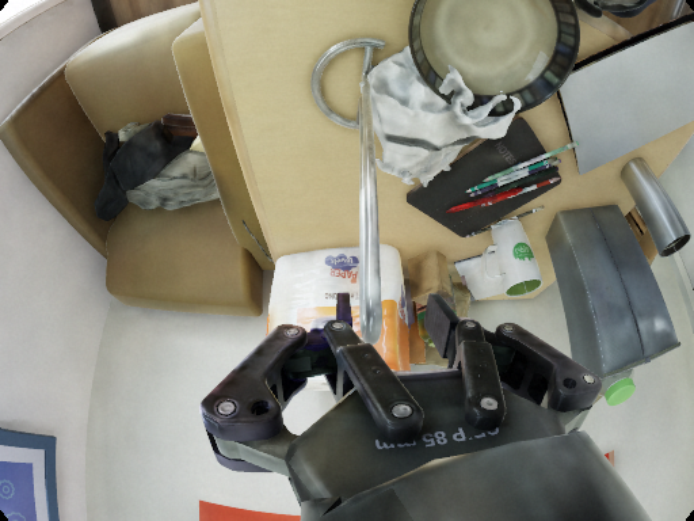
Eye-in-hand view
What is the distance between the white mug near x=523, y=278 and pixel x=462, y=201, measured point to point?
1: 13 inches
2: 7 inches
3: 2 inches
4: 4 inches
2

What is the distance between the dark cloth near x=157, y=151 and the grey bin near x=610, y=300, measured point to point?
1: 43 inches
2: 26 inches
1

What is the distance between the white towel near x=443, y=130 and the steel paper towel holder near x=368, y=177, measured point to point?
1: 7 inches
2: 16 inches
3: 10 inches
1

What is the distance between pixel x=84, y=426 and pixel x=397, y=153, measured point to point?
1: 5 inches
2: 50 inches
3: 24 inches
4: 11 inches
2

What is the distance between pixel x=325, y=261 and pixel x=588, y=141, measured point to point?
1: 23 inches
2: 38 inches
1

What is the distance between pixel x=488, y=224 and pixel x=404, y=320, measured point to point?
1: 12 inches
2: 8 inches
1

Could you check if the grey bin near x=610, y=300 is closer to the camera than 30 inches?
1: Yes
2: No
1

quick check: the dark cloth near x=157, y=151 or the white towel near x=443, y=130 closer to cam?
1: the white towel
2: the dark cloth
1

